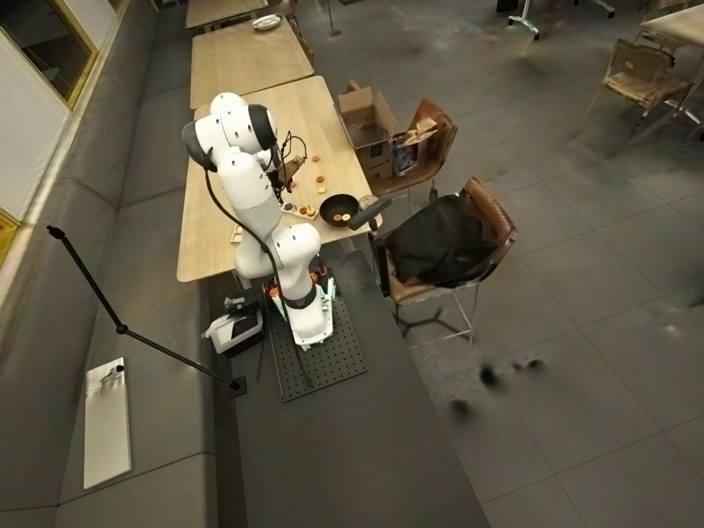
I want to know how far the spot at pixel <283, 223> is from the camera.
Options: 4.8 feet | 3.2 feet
4.8 feet
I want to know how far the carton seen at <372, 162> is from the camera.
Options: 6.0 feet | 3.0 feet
6.0 feet
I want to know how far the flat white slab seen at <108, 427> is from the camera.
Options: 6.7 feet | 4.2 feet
4.2 feet
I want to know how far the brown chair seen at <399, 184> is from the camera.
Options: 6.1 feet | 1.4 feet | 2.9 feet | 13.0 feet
6.1 feet
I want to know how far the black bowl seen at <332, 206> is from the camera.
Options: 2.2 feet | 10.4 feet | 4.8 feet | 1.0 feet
4.8 feet
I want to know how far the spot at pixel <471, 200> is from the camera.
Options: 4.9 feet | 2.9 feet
4.9 feet
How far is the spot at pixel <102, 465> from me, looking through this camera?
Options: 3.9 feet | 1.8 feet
3.9 feet
